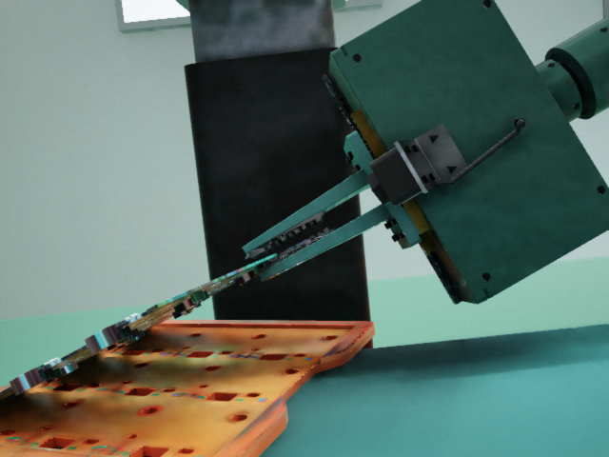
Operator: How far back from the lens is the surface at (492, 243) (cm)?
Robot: 33.0 cm.
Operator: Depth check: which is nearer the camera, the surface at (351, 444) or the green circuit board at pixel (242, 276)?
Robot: The surface at (351, 444).
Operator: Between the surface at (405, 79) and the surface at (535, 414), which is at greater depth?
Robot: The surface at (405, 79).
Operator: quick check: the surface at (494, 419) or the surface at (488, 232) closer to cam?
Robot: The surface at (494, 419).
